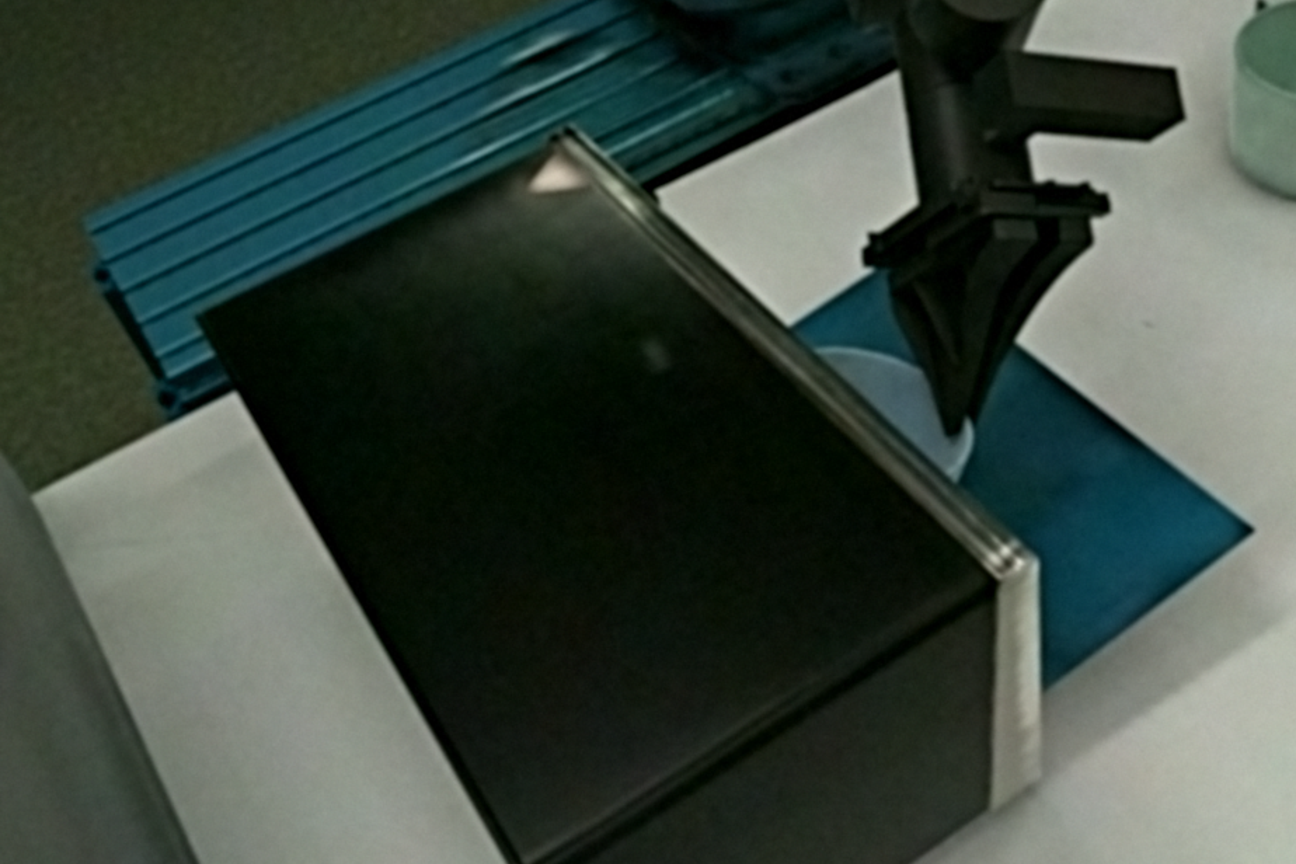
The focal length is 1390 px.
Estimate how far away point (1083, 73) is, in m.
0.588
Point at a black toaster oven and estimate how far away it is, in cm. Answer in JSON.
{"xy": [741, 678], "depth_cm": 50.5}
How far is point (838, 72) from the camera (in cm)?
109.0
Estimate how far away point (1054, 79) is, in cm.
58.1
